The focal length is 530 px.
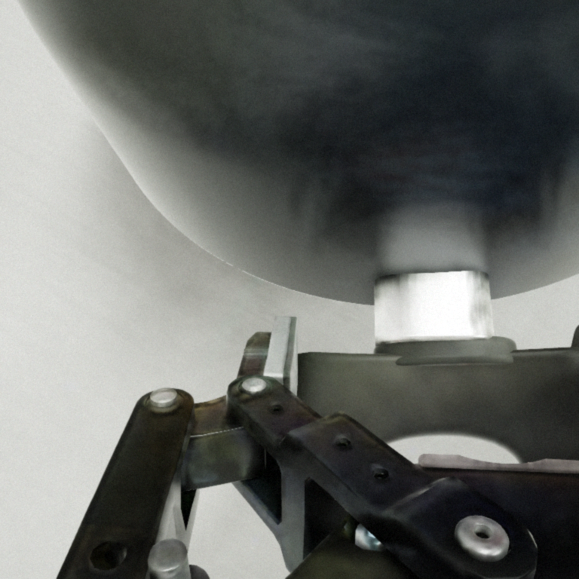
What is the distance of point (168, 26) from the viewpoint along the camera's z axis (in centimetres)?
9.4

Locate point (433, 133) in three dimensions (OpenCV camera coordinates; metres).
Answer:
(0.025, -0.027, 0.093)

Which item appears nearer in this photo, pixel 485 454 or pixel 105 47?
pixel 105 47

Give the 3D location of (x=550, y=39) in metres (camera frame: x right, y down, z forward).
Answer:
(0.040, -0.038, 0.081)

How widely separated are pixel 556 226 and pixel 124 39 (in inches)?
4.00

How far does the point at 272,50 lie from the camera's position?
8.9 cm

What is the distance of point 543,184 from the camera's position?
0.346 ft

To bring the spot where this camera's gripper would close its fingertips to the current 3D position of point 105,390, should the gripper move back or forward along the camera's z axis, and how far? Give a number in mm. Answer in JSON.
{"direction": "forward", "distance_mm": 123}

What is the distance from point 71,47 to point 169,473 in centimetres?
9.1

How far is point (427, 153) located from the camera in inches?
3.83

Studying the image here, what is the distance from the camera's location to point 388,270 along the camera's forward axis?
142mm

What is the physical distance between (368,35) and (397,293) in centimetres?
7.3

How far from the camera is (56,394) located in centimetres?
29.2

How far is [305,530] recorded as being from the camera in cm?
9.5

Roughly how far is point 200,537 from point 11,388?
0.132m

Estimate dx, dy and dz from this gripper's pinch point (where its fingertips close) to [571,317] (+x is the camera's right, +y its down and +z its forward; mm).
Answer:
(106, 1, 113)

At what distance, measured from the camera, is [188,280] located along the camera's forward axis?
28.9cm

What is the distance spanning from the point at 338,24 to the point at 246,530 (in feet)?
0.881

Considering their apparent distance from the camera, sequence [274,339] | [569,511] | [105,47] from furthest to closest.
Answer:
[274,339] → [105,47] → [569,511]

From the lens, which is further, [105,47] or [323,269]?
[323,269]

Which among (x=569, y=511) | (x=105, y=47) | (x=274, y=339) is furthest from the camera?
(x=274, y=339)

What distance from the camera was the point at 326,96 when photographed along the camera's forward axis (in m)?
0.092

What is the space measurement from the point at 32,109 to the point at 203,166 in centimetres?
22.3

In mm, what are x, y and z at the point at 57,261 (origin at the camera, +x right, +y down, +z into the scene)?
(-127, -15, 292)

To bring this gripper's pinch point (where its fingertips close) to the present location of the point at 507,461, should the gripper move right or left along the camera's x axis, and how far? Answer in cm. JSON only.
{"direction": "right", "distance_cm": 7.3}

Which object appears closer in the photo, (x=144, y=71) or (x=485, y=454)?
(x=144, y=71)

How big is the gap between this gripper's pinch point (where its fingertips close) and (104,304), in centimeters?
18.9
